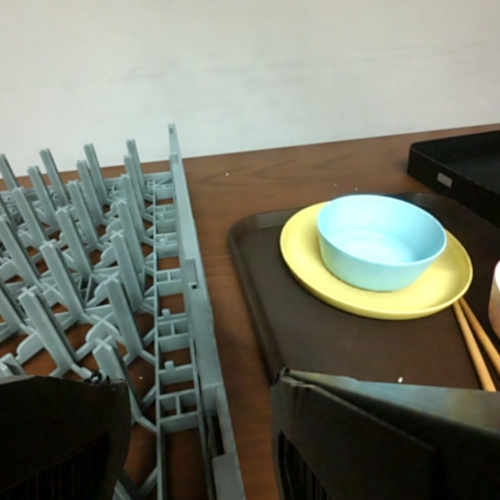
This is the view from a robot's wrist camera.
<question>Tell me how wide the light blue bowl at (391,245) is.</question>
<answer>114 mm</answer>
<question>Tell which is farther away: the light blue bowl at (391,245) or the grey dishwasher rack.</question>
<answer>The grey dishwasher rack</answer>
